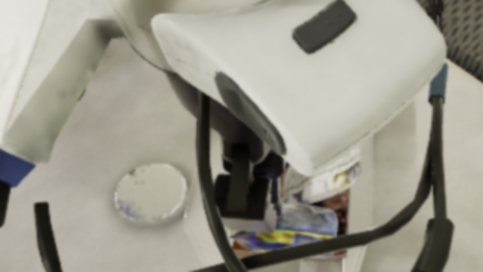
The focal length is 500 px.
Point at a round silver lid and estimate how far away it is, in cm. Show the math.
Pixel: (163, 197)
Edge pixels: (118, 212), (184, 179)
Apparent size = √((184 − 118)² + (212 − 179)²) = 74 px
Actual size ≈ 6.3 cm
Distance = focal length × actual size / apparent size = 500 × 6.3 / 74 = 42.6 cm
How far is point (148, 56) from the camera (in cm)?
18.3
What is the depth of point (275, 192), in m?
0.30
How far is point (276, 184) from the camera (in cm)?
29.5
